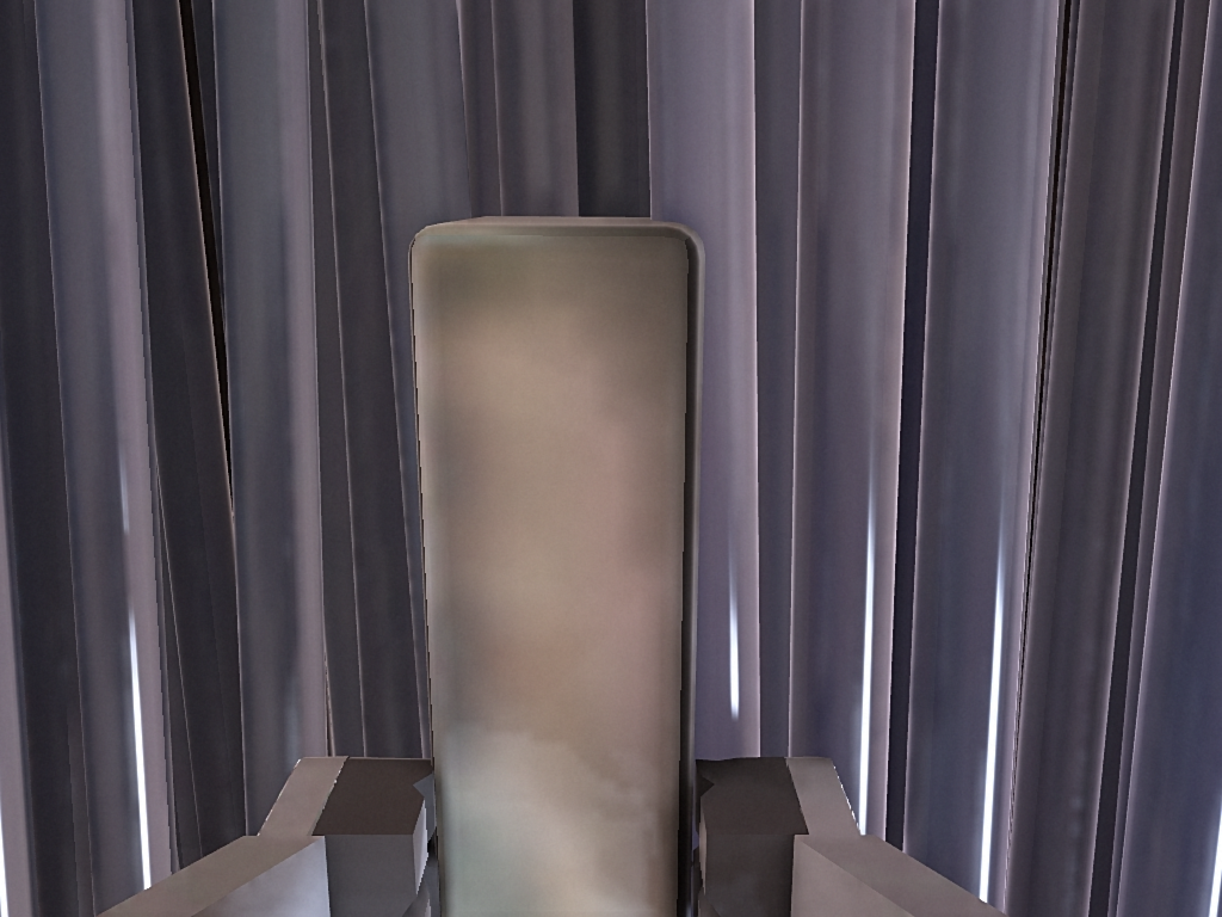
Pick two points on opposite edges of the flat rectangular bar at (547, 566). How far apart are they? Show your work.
Actual size ≈ 2.7 cm
Opposite edges: (422, 566), (698, 566)
Size in pixels = 698 - 422 = 276 px
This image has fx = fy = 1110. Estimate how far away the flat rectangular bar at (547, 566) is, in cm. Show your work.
Distance = focal length * actual size / size in pixels = 1110 * 2.7 / 276 = 10.9 cm
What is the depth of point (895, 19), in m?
0.098
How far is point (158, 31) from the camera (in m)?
0.153
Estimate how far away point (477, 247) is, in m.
0.099
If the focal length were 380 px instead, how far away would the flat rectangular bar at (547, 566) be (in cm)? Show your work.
Distance = focal length * actual size / size in pixels = 380 * 2.7 / 276 = 3.7 cm
